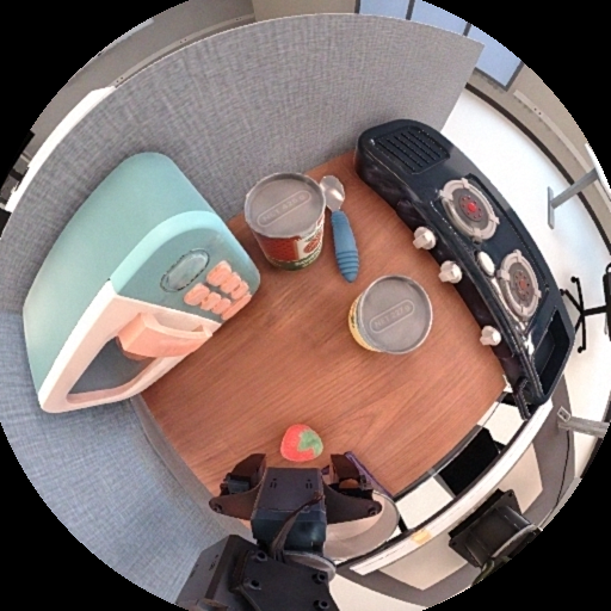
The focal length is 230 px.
**Question:** Say whether the tomato sauce can near column 277, row 216 sits closer to the lens than the spoon near column 345, row 236 does.
**Answer:** yes

**Question:** Give the depth of the point at column 382, row 251 relative to the camera. (Unit: cm)
**Answer:** 23.9

**Question:** Could you estimate how far the red strawberry near column 304, row 448 is from the camera? (Unit: cm)
**Answer:** 17.6

